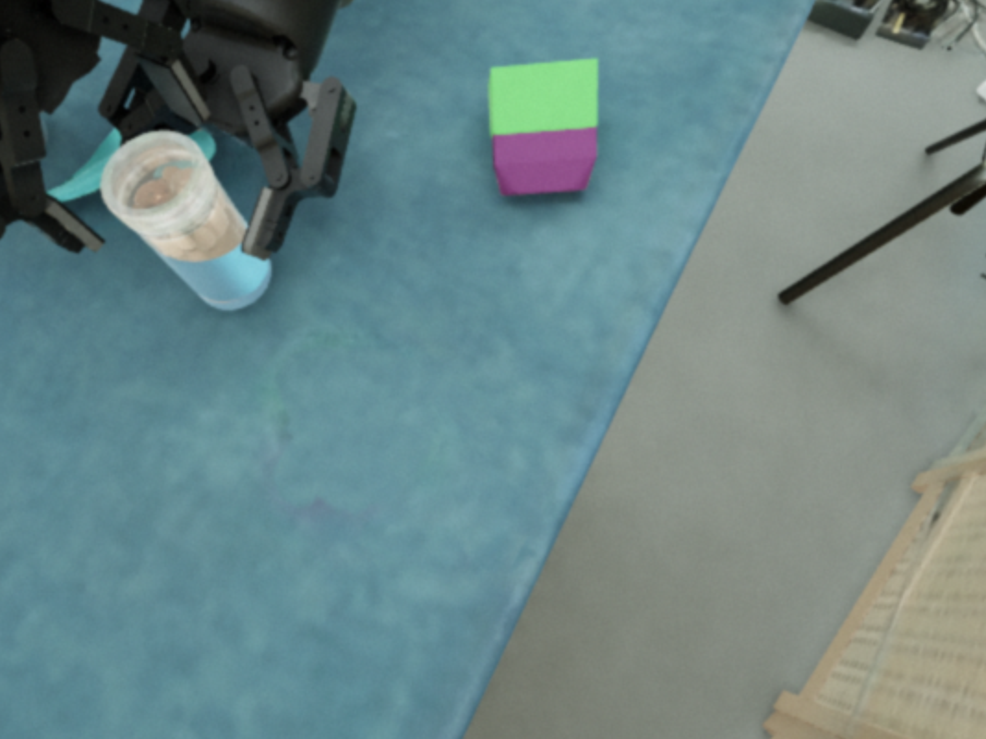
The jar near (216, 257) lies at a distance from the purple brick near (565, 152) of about 0.217 m.
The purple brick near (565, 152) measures 0.036 m across.
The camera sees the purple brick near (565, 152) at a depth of 0.371 m.
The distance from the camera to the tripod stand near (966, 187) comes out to 0.899 m.
